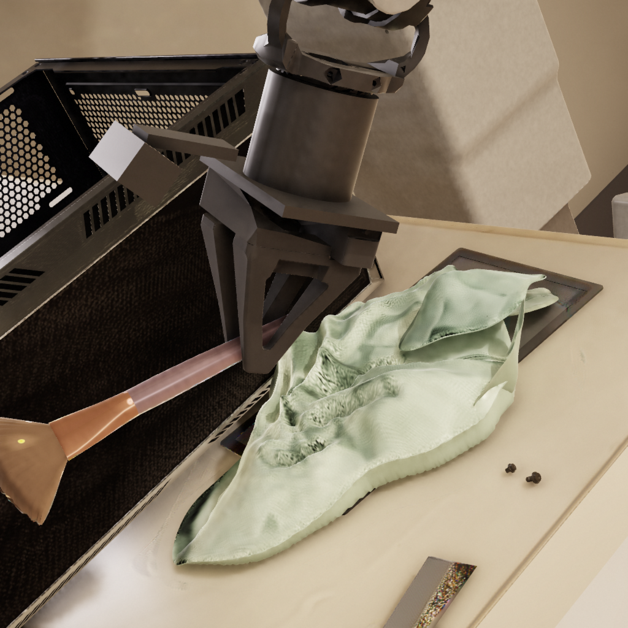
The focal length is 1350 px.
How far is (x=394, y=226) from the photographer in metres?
0.664

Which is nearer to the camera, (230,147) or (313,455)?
(230,147)

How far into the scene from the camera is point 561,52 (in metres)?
2.538

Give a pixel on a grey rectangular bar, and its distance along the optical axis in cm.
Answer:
(408, 612), 71.2 cm

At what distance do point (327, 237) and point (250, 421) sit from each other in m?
0.289

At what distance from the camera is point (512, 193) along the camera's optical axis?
48.40 inches

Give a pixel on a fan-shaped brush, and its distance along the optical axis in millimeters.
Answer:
(35, 456), 669 millimeters

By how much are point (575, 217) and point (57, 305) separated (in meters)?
1.931

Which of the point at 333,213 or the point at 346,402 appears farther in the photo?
the point at 346,402

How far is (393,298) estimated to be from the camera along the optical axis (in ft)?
3.072

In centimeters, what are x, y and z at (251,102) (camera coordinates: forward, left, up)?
(91.0, 4.2, 14.3)

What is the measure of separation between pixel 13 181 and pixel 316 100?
60.3 cm

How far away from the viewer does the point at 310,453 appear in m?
0.832

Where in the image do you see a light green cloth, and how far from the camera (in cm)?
(373, 416), 81.8 cm

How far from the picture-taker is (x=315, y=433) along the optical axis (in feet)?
2.744

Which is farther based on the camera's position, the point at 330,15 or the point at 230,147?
the point at 330,15

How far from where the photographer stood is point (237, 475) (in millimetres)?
860

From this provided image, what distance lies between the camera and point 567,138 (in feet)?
4.157

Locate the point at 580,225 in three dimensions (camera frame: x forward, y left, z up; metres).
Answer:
(2.623, -0.518, 0.171)

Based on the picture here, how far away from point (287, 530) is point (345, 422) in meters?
0.078
